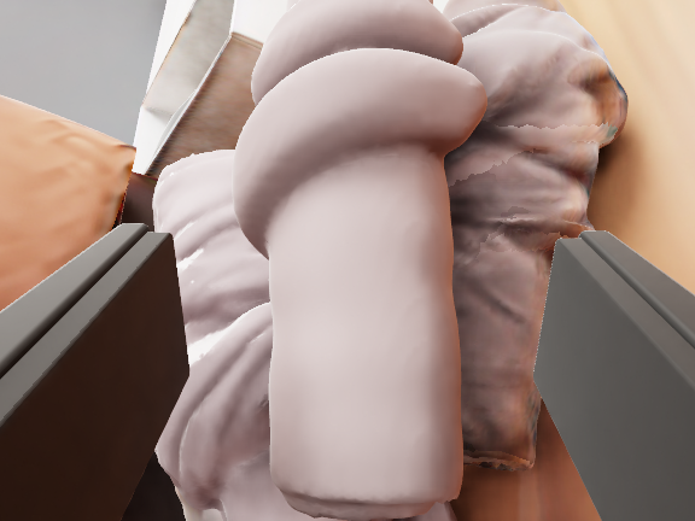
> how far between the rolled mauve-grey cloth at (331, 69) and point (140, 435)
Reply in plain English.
A string stretched from the rolled mauve-grey cloth at (331, 69) to point (140, 435) would measure 2.1 in.
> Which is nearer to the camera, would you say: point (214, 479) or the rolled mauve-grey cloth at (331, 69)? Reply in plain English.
Of point (214, 479) and the rolled mauve-grey cloth at (331, 69), the shallower in depth is the rolled mauve-grey cloth at (331, 69).
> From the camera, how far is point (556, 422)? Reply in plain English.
Seen from the camera, point (556, 422) lies at a depth of 2.8 in.
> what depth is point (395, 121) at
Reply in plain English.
In camera coordinates, point (395, 121) has a depth of 3.2 in.
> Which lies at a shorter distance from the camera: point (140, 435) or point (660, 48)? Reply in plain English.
Measured from the camera, the closer of point (140, 435) and point (660, 48) is point (140, 435).
